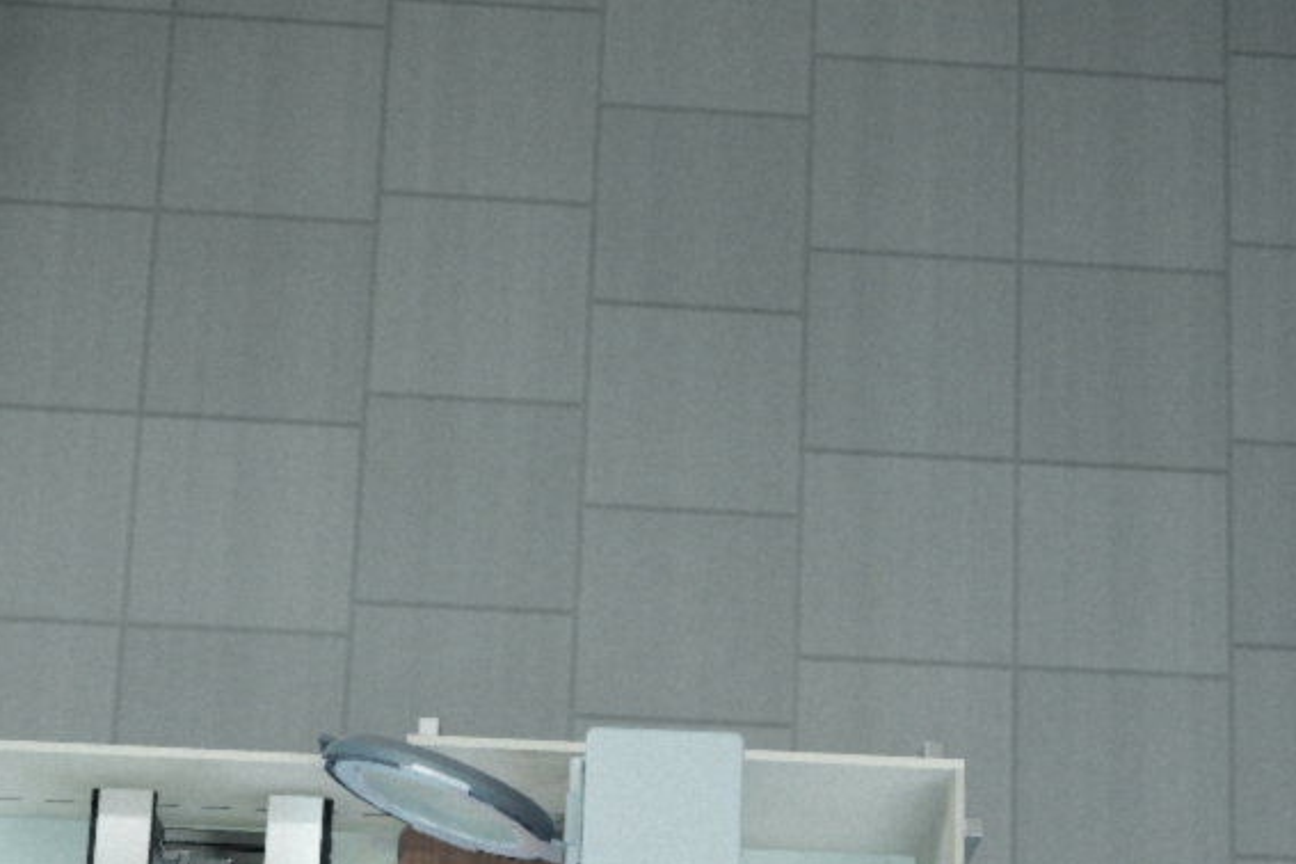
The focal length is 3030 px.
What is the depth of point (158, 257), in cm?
423.2
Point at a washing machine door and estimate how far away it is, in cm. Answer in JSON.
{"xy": [419, 794], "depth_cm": 296.3}
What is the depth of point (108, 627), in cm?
410.2
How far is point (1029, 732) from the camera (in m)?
4.188
